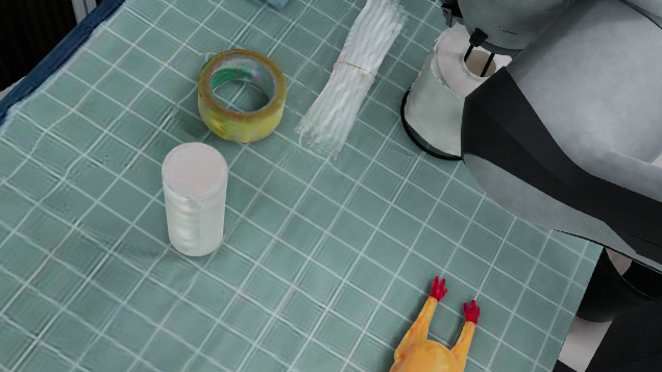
Input: Measure the rubber chicken @ <420, 360> to the yellow tape roll @ <234, 126>, straight line. I need it in cm. Format: JSON
Output: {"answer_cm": 33.9}
Input: Is the yellow tape roll @ <234, 126> more remote from the camera than the spot at pixel <656, 128>? Format: JSON
Output: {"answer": true}
Input: Could you figure out which of the spot at pixel <606, 301> and the spot at pixel <222, 208> is farther away? Format: JSON
Output: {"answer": "spot at pixel <606, 301>"}
